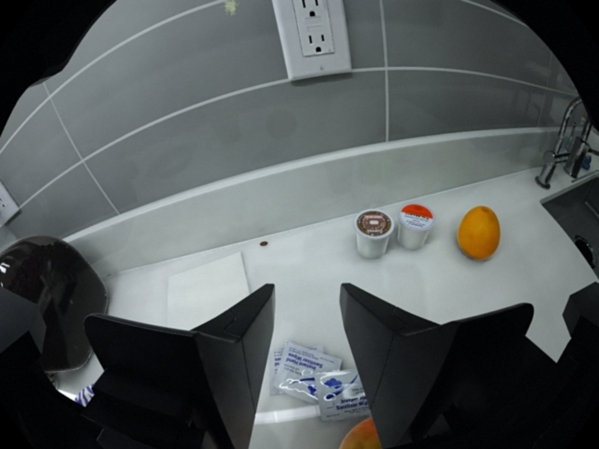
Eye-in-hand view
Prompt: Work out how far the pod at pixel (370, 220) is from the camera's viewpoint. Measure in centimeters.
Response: 27.2 cm or so.

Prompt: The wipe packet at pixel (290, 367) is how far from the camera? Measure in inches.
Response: It's roughly 8.3 in from the lens.

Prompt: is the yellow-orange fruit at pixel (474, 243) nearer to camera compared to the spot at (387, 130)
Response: yep

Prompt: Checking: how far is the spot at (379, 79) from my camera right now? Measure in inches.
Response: About 9.2 in.

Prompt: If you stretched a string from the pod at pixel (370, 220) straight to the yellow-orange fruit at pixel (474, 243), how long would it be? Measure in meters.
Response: It's about 0.137 m.

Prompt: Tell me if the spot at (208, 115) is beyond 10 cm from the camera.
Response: yep

